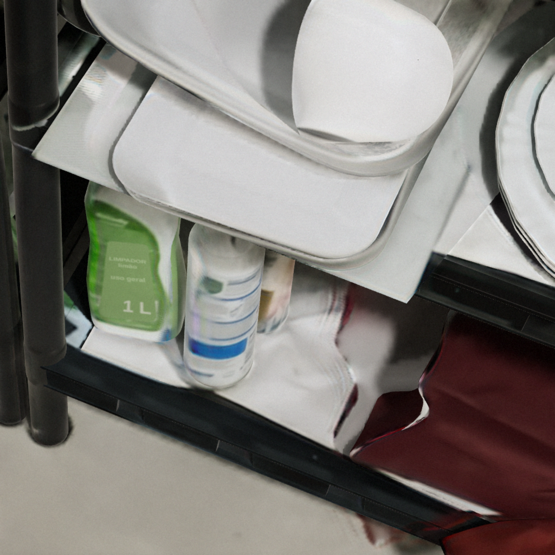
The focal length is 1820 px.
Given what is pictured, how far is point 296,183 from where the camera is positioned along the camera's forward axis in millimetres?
1242

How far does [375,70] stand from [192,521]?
0.620 m

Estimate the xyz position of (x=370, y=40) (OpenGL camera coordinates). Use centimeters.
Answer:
(5.9, 15.0, -115.1)

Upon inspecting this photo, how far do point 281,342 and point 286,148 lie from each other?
35.0cm

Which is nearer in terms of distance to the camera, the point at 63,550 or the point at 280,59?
the point at 280,59

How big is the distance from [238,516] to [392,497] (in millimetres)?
194

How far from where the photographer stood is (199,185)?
4.053ft

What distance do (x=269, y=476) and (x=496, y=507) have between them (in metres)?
0.200

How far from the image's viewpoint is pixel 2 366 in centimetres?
159.6

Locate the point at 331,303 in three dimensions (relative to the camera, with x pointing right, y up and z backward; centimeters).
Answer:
(4.8, -2.3, -160.2)

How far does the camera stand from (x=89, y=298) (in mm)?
1532

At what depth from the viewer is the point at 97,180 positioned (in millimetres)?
1250

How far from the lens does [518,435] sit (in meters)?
1.430

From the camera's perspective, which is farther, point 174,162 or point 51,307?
point 51,307

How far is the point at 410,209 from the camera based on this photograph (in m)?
1.254

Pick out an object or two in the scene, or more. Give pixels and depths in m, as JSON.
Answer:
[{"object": "white bowl", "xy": [370, 45], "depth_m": 1.150}, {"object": "white cylindrical container", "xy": [223, 330], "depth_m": 1.469}]

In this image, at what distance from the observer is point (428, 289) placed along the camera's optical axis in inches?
49.30

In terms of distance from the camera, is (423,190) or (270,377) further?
(270,377)
